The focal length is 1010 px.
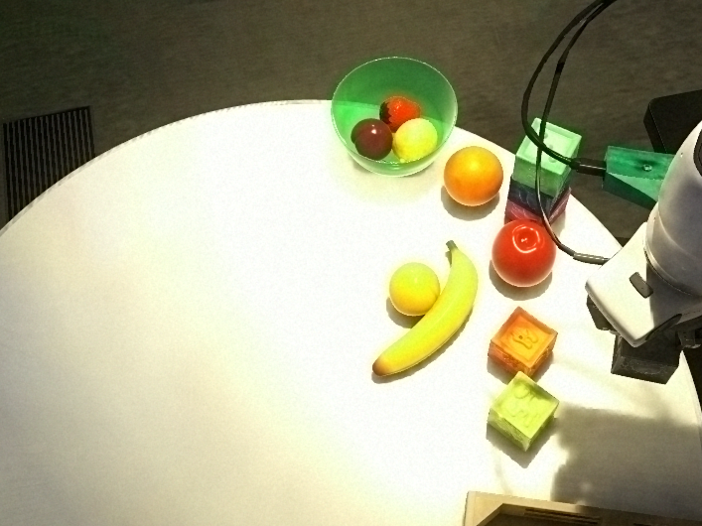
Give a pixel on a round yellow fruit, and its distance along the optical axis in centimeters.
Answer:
(406, 293), 112.9 centimeters

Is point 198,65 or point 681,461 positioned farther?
point 198,65

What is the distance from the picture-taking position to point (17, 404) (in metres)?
1.15

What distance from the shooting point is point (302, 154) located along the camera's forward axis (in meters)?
1.27

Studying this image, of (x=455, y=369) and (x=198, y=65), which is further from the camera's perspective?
(x=198, y=65)

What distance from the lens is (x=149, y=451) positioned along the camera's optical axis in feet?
3.68

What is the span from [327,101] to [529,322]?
407 mm

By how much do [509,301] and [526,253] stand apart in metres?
0.08

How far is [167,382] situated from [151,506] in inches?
5.46

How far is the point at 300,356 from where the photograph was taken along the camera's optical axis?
3.794ft

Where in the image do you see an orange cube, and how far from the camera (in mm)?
(511, 346), 1093 mm

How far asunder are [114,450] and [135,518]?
8.0 cm

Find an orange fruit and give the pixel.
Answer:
[476,169]

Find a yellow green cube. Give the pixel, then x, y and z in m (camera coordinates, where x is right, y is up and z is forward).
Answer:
(528, 418), at (0.187, -0.163, 1.057)

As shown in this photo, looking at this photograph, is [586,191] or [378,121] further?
[586,191]

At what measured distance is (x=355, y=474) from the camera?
109.6 centimetres

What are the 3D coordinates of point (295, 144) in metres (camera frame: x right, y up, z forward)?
(-0.070, 0.150, 1.277)

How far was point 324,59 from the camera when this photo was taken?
2.63 metres

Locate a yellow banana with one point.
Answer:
(458, 299)

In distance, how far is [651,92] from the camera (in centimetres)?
252.6

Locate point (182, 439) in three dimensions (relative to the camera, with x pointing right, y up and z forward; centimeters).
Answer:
(-18.6, -19.4, 112.4)

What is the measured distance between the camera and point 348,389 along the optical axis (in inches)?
44.75

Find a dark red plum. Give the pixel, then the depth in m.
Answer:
[370,141], 1.213 m
